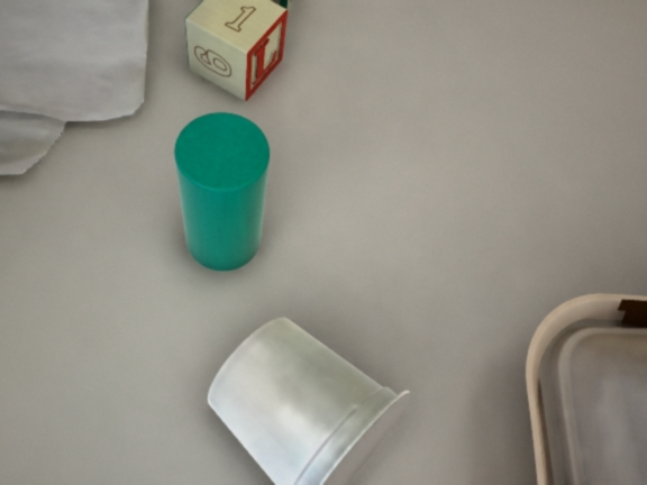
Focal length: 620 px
Give the depth of the cube located at [224, 46] relative to the camera. (in millimeters) Answer in a sentence. -> Its depth is about 245 millimetres.
Tell me which of the surface at [573, 253] and the green cylinder block located at [227, 231] is more distant from the lens. Answer in a sentence. -> The farther one is the surface at [573, 253].
For the log: distance between the cube located at [224, 46] and the white cylinder located at [278, 366]? (in millimeters) Answer in a sentence. -> I get 134 millimetres.
